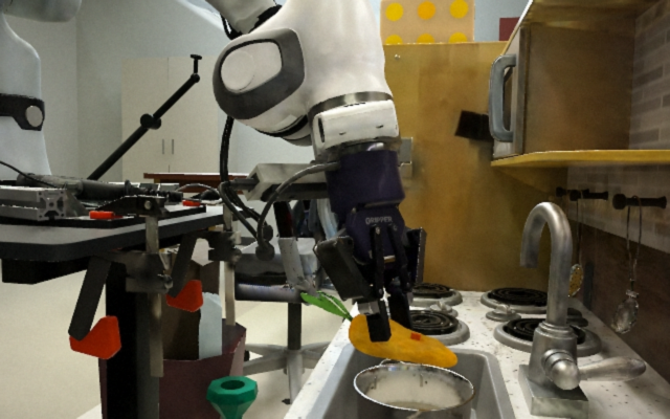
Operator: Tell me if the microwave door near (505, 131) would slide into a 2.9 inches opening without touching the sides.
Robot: Yes
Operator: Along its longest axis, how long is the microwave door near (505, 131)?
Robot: 6.2 inches
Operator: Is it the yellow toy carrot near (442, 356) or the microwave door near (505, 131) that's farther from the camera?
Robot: The microwave door
